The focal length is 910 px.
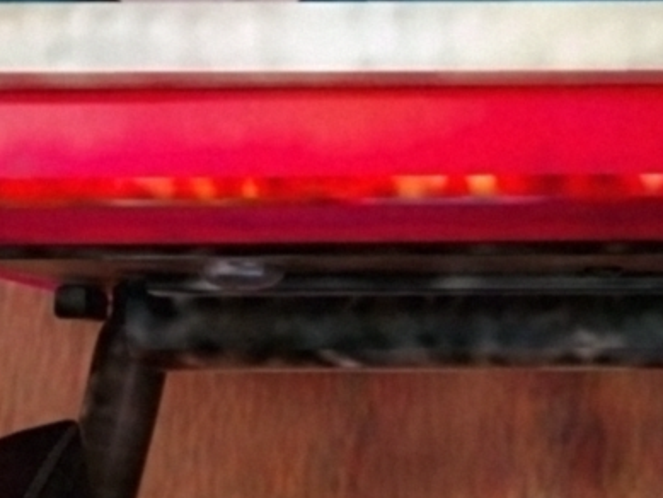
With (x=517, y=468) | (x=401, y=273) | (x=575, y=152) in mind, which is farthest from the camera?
(x=517, y=468)

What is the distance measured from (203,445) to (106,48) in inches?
3.77

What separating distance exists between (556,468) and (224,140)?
3.95 inches

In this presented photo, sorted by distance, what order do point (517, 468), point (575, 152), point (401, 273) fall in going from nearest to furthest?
point (575, 152)
point (401, 273)
point (517, 468)

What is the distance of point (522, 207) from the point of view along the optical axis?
0.228 ft

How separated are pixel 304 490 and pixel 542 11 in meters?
0.103

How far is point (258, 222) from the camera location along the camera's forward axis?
7.8 centimetres

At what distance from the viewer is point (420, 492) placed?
0.486 feet

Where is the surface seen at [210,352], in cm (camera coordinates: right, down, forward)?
(-1.4, 1.2, 10.8)

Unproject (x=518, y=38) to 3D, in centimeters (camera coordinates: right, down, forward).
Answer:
(1.4, -1.6, 6.7)

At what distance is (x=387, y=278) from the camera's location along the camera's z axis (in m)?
0.100

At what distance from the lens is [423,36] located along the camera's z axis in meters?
0.067

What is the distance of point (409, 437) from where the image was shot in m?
0.150

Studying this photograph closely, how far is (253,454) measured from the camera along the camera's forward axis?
151 millimetres

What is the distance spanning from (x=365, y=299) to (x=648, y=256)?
3.3cm

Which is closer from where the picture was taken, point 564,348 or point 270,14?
point 270,14

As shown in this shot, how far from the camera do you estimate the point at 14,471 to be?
75mm

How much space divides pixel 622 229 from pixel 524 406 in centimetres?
7.5

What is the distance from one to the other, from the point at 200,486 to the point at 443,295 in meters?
0.067

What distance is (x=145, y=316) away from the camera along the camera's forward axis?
10.7 centimetres

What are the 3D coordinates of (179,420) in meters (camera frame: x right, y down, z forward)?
(-0.025, 0.029, 0.153)

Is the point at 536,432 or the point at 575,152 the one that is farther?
the point at 536,432

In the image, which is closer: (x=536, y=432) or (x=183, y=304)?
(x=183, y=304)
